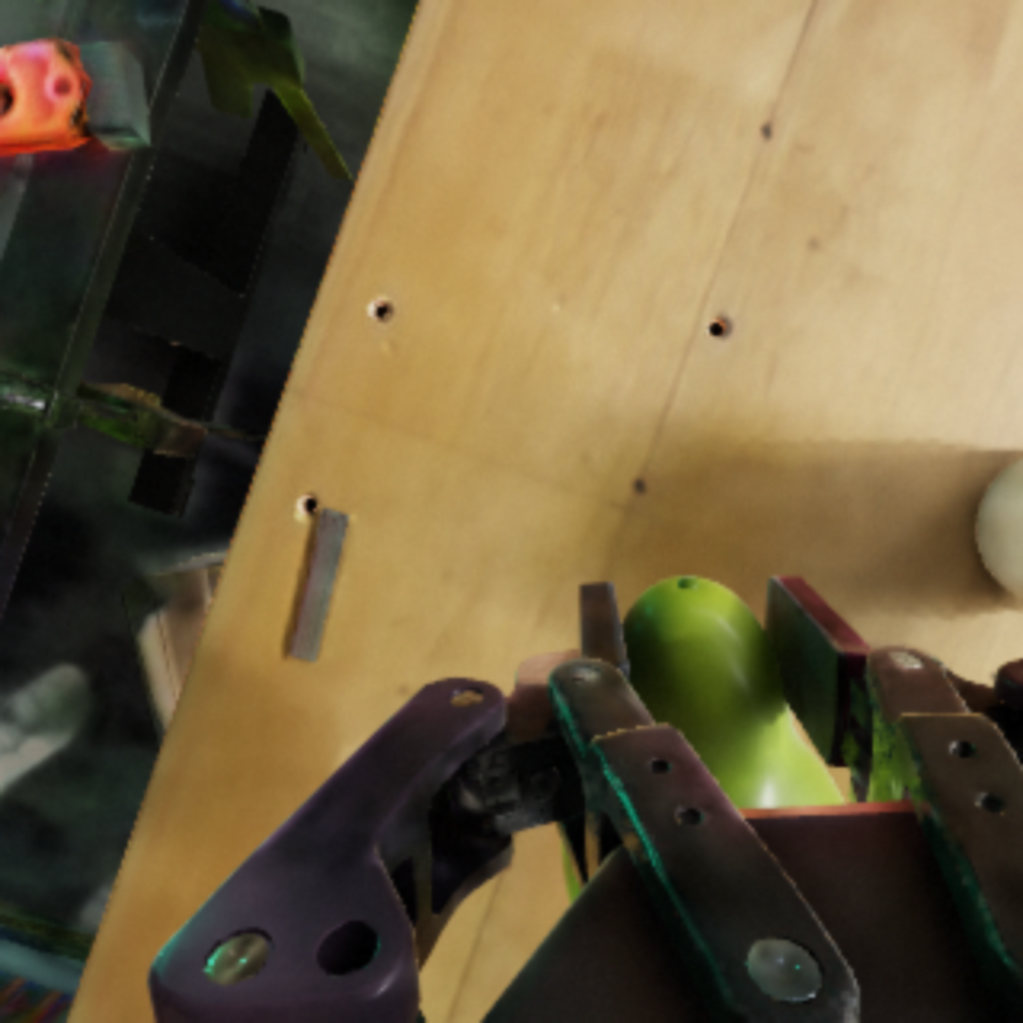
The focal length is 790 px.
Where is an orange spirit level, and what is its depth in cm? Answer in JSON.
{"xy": [46, 84], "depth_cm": 36.0}
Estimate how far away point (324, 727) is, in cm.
31.1
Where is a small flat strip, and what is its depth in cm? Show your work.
Location: (330, 551)
Opposite edges: (301, 658), (336, 511)
Span in the image = √((336 - 301)² + (658 - 511)²) = 151 px
Real span ≈ 5.9 cm
Depth = focal length · real span / span in the image = 790 · 5.9 / 151 = 30.9 cm
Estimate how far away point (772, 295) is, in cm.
31.1
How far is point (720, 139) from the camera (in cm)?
30.8
